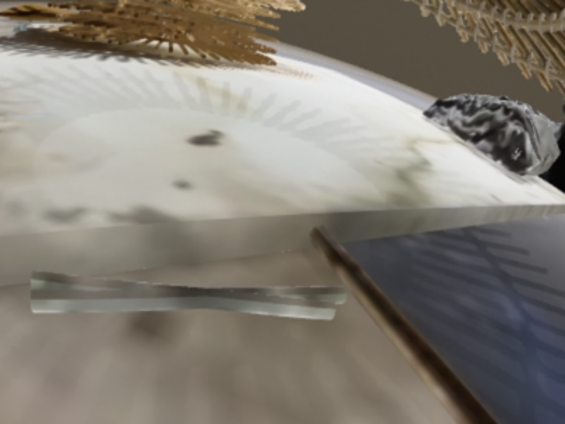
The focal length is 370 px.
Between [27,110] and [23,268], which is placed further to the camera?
[27,110]

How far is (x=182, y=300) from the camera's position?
2.95 inches

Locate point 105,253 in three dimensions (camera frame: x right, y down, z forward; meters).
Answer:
(-0.041, 0.009, 0.078)

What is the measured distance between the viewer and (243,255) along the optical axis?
0.334 feet

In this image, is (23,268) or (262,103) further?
(262,103)

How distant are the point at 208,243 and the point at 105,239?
1.06 inches

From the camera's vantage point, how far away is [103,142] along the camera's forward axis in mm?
113

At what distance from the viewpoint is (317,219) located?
11.0 centimetres

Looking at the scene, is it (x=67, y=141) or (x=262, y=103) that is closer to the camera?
(x=67, y=141)

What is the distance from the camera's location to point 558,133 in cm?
34.8

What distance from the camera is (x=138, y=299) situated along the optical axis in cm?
7.1

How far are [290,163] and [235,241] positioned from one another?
0.05 m

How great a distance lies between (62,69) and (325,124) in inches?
6.88

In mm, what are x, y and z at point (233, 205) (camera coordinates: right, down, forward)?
(-13, -2, 98)

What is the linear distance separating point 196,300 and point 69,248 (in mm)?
31

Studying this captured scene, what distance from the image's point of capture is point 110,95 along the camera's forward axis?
0.537 ft

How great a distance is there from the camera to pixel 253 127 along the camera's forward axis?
6.75 inches

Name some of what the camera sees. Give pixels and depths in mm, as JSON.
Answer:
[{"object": "thin grey strip", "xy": [46, 292], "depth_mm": 63}]
